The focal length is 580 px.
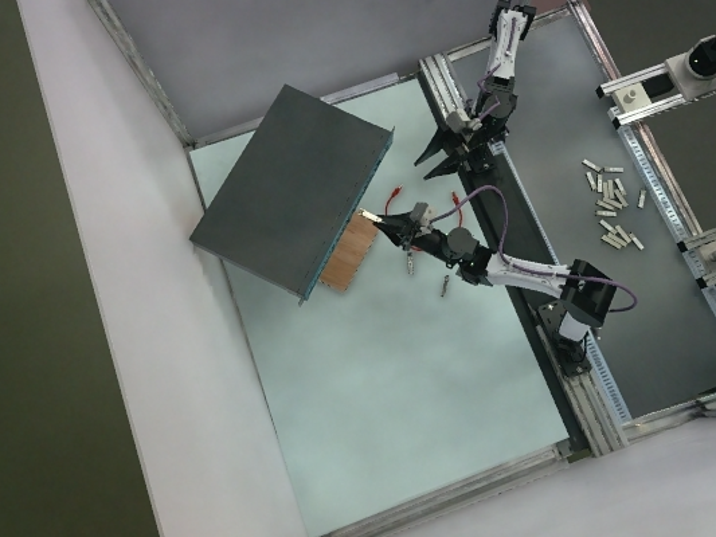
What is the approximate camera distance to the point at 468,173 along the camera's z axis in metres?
1.67

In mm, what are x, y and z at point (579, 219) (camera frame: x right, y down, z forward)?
(628, -139, 1619)

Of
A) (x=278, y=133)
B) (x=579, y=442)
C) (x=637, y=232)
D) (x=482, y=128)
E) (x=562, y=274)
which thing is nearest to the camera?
(x=562, y=274)

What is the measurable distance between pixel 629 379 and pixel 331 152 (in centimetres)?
97.6

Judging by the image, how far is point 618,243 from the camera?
159.2 centimetres

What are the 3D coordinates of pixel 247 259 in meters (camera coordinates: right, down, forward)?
(-0.240, -0.019, 1.261)

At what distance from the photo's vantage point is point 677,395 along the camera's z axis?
149.7 cm

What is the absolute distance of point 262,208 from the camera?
129.5 cm

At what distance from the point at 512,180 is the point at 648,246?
0.42 meters

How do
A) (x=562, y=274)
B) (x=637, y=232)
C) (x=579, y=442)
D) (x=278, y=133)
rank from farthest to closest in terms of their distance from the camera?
1. (x=637, y=232)
2. (x=579, y=442)
3. (x=278, y=133)
4. (x=562, y=274)

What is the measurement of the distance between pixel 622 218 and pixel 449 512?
3.069 feet

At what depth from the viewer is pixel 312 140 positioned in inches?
52.93

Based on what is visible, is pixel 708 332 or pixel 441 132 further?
pixel 708 332

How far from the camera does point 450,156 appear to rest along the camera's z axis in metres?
1.26

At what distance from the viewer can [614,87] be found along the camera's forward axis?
5.406 feet

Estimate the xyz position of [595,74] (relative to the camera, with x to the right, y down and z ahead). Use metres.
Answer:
(0.722, -0.590, 1.735)

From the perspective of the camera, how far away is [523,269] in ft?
3.86

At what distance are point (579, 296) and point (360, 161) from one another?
1.857ft

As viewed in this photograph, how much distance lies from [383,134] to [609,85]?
76.0 cm

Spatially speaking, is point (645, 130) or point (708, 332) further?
point (645, 130)

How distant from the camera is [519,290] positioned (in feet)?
5.19

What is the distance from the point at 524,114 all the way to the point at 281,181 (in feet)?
2.68

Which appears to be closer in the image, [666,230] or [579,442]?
[579,442]
